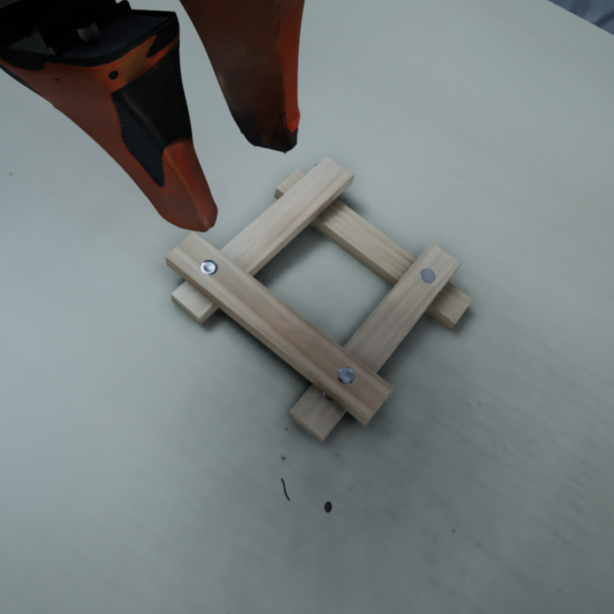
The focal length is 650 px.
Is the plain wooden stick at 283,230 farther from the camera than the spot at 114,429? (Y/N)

Y

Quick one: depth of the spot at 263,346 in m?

0.281

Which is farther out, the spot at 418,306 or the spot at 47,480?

spot at 418,306

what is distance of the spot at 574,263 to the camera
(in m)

0.340

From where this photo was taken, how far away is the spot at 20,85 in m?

0.333

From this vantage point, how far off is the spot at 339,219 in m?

0.316

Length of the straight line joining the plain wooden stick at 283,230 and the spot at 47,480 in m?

0.144

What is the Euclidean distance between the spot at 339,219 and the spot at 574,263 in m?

0.128

